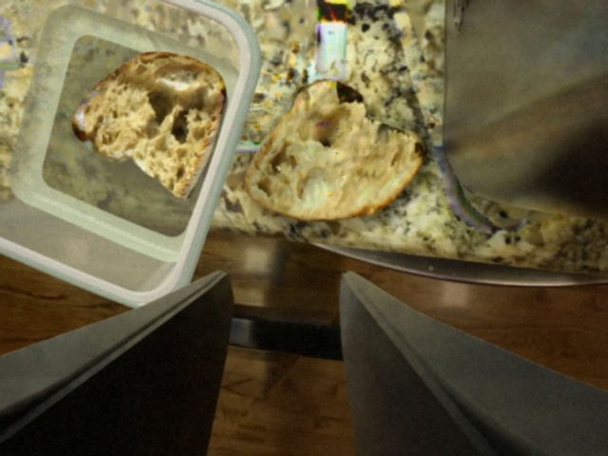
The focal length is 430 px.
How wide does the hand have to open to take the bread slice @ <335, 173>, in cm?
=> 8.8 centimetres
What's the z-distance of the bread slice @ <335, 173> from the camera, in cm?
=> 26.3 centimetres
